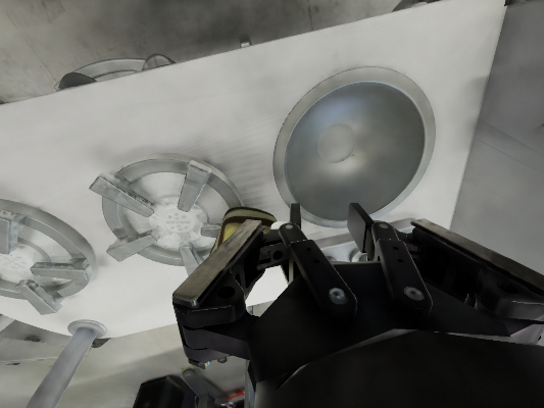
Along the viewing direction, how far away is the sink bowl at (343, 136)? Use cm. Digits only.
26.3
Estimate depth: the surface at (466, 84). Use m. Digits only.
0.180
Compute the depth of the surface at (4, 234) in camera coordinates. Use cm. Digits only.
21.4
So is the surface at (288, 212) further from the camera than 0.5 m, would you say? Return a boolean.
False
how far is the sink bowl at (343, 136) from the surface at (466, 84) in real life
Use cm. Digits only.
12.1
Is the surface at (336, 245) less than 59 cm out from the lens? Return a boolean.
True
